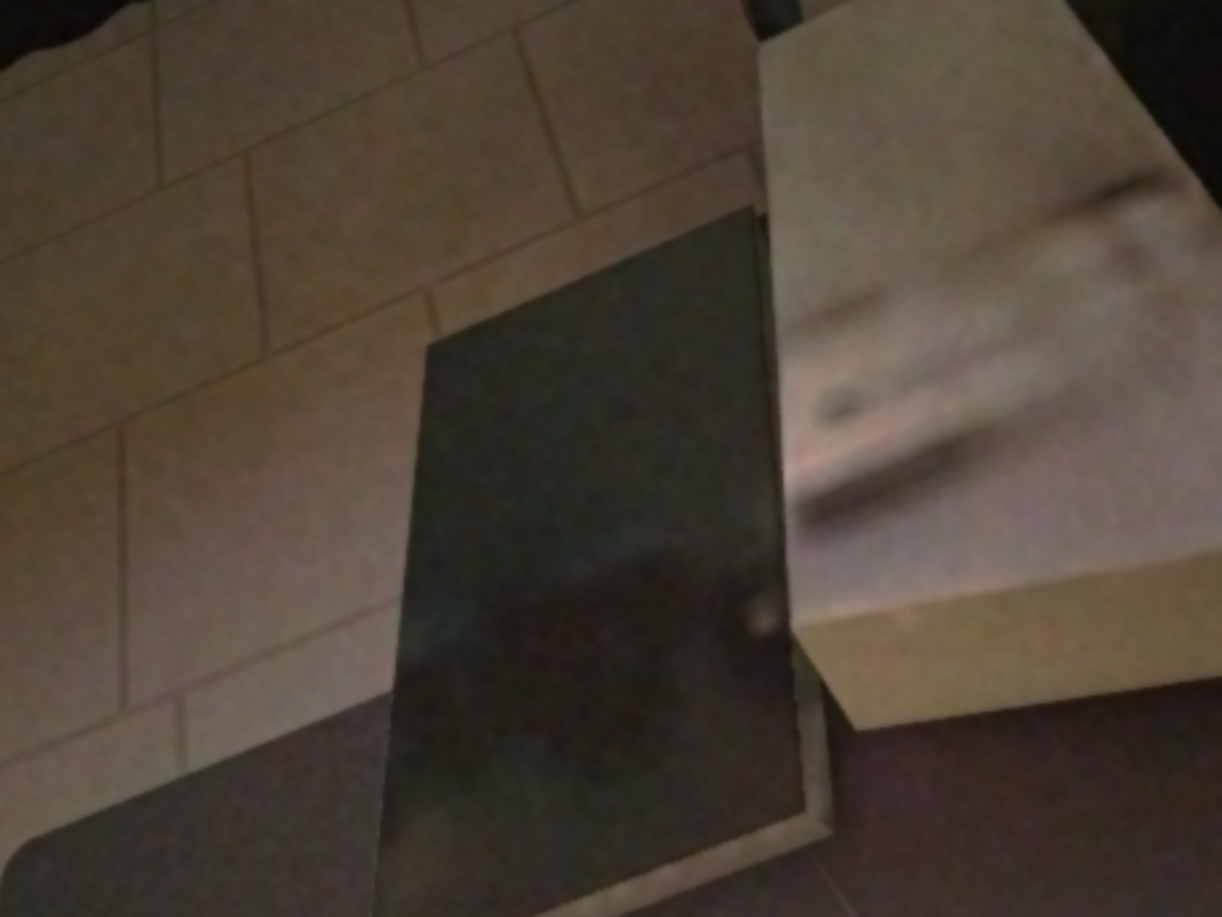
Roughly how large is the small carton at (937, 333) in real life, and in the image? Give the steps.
True size: about 13.4 cm
Edges: (762, 98), (1194, 678)
Size in pixels = sqrt((1194 - 762)^2 + (678 - 98)^2) = 723 px
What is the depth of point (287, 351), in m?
1.005
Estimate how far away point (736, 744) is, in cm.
17.9
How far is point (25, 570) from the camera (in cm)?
96.1
